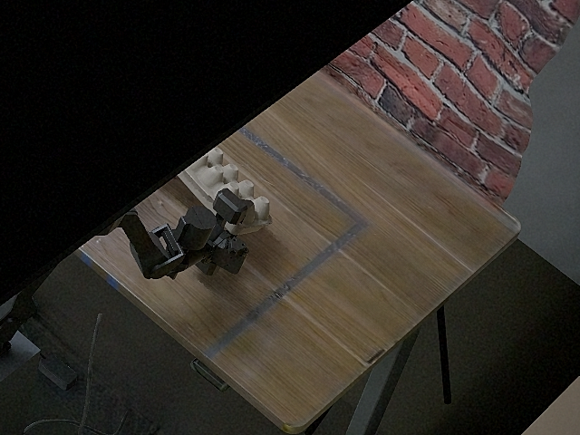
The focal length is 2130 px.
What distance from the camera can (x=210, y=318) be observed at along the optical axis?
4.009 meters

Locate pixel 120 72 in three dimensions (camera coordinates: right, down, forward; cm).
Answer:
(-17.2, -14.8, 216.7)

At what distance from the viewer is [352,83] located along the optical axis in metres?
4.471

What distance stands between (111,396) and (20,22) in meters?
2.794

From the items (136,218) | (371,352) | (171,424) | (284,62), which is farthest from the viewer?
(171,424)

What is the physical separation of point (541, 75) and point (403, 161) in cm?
86.9

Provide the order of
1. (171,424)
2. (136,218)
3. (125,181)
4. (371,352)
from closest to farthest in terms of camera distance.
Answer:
(125,181)
(136,218)
(371,352)
(171,424)

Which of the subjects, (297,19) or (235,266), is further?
(235,266)

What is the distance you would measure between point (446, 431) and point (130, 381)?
0.757m

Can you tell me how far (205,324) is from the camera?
3.997m

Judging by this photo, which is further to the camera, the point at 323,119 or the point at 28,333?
the point at 28,333

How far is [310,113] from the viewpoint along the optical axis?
4396 mm

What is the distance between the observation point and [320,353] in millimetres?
4010

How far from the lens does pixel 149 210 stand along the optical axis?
4.143 metres

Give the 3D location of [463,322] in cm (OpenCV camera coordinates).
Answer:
(42.9, 25.9, 526.3)

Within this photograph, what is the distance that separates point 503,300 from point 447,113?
113.0cm

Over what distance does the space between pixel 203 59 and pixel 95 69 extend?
0.116 m

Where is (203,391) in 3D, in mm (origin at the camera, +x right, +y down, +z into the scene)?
(-202, 405, 4968)

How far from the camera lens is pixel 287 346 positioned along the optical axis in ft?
13.139

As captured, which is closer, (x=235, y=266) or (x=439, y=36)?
(x=235, y=266)

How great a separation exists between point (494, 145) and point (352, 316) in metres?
0.480

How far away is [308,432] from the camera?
493.1 cm

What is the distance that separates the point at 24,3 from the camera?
7.218 feet
